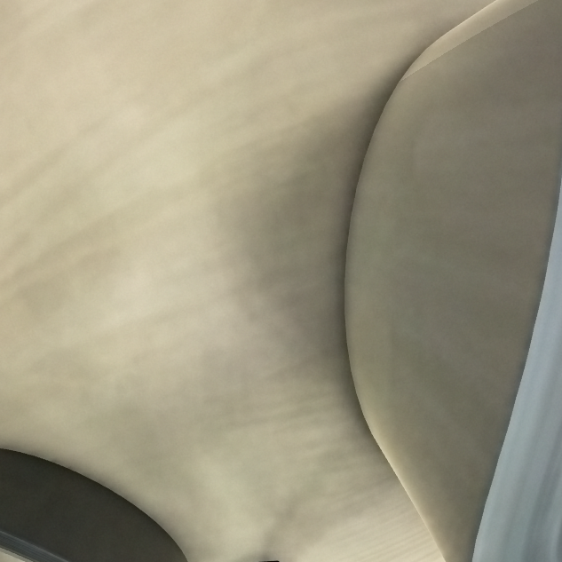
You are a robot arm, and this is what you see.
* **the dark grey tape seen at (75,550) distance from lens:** 5 centimetres
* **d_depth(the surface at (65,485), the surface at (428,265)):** 2 centimetres
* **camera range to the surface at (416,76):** 6 centimetres
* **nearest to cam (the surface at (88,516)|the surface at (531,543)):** the surface at (531,543)
